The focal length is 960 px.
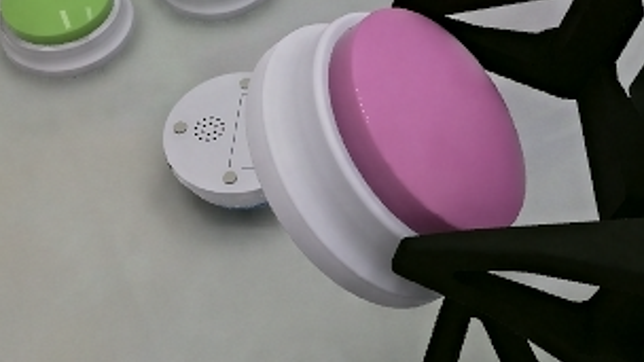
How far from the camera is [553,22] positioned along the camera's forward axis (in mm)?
657

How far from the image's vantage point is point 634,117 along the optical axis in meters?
0.299

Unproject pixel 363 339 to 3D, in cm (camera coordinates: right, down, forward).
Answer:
(2.4, 8.9, 54.2)

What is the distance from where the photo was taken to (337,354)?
539mm

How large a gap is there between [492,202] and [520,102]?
1.252ft

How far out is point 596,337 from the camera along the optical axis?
258 millimetres

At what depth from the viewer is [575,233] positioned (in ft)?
0.754

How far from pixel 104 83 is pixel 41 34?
49 millimetres

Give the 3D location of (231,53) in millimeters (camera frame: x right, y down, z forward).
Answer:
(-60, -87, 665)

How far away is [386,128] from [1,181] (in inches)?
17.29

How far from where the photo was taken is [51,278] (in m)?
0.583

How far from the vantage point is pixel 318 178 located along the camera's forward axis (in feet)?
0.801

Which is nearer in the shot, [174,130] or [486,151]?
[486,151]

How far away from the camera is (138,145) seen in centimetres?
62.9

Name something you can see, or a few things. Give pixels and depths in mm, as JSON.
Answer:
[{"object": "round button", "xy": [327, 117], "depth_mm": 242}]

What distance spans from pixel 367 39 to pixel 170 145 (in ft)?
1.109
